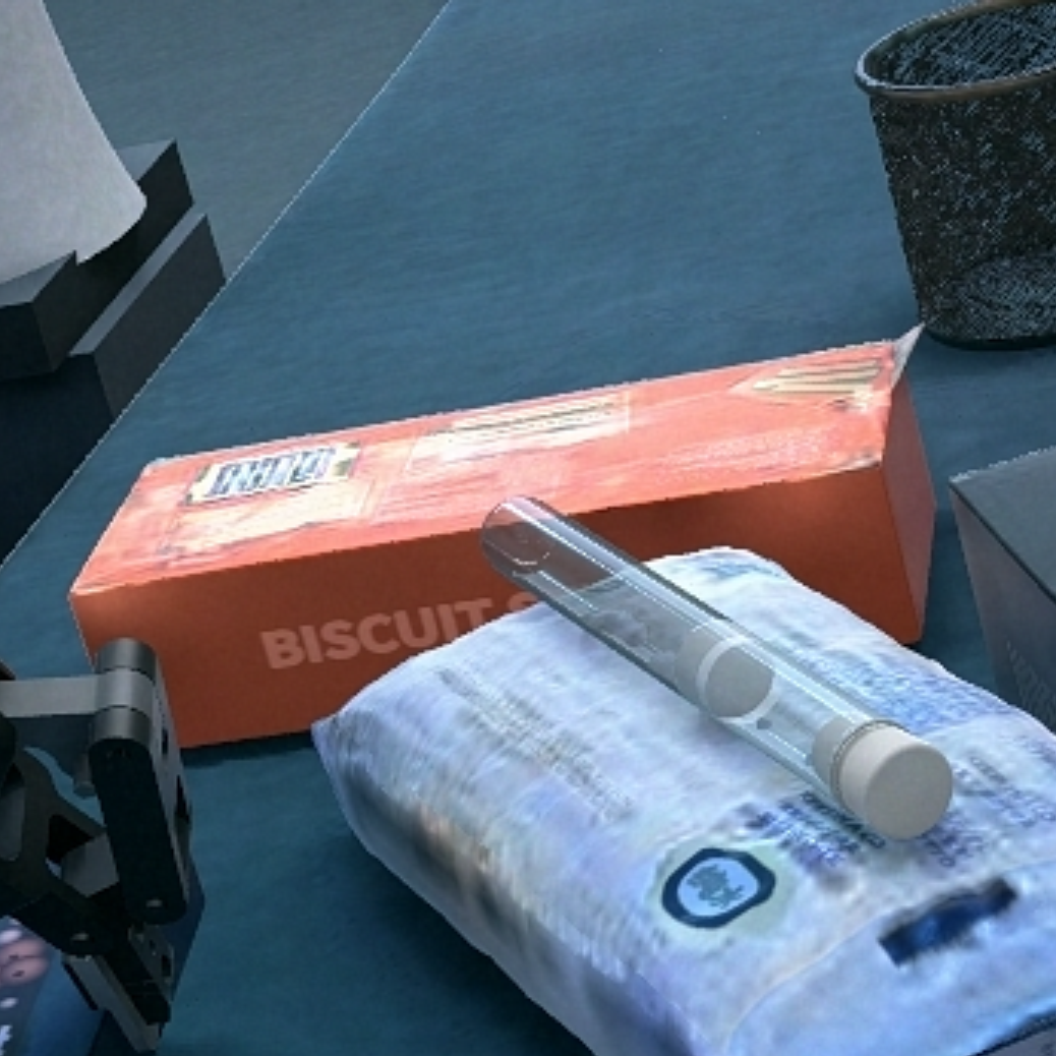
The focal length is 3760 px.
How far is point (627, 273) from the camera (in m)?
1.277
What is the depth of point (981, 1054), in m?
0.706
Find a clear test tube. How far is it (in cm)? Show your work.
Location: (663, 627)
Edges: (659, 682), (711, 607)
Apparent size = √((711 - 659)² + (682 - 607)²) = 91 px
Physical size ≈ 2.0 cm
Depth = focal length · physical size / apparent size = 3760 · 2.0 / 91 = 82.6 cm
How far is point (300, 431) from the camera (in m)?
1.215
